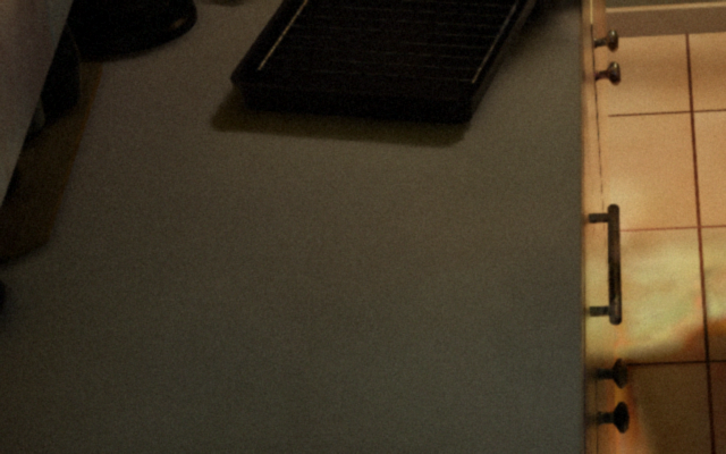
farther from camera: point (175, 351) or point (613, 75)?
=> point (613, 75)
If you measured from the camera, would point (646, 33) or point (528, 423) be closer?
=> point (528, 423)
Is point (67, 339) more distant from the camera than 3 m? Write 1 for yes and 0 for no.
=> 0
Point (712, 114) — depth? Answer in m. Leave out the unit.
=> 4.26
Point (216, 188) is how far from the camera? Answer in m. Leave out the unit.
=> 2.39
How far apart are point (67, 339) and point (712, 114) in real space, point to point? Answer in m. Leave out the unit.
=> 2.24
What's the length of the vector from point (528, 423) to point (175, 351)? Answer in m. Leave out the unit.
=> 0.32
